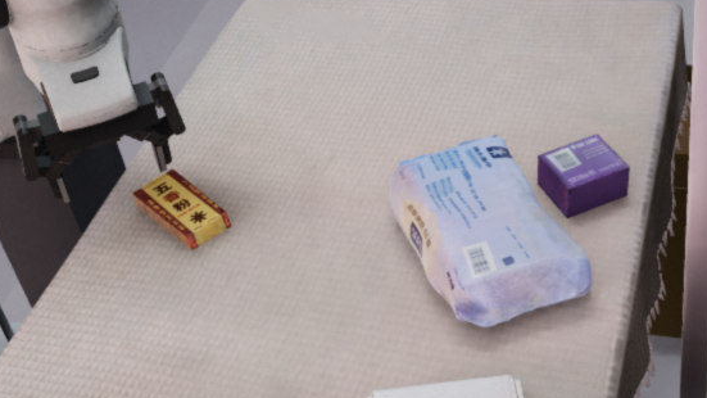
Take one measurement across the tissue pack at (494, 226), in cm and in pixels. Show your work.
Actual size ≈ 12.5 cm
Edges: (423, 265), (538, 203)
Apparent size = √((538 − 423)² + (265 − 203)²) = 131 px
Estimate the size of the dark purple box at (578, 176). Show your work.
Actual size ≈ 8.7 cm
Edges: (542, 190), (623, 160)
Apparent size = √((623 − 542)² + (190 − 160)²) = 86 px
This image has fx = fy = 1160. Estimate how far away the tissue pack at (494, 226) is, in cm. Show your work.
Depth = focal length × actual size / apparent size = 1160 × 12.5 / 131 = 110.7 cm
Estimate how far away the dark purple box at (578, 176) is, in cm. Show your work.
Depth = focal length × actual size / apparent size = 1160 × 8.7 / 86 = 117.3 cm
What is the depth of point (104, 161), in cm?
156.7
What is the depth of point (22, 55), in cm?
91.4
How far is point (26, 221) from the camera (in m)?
1.547
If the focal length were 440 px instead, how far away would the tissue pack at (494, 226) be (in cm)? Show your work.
Depth = focal length × actual size / apparent size = 440 × 12.5 / 131 = 42.0 cm
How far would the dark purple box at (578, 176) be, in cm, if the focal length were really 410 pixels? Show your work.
Depth = focal length × actual size / apparent size = 410 × 8.7 / 86 = 41.5 cm
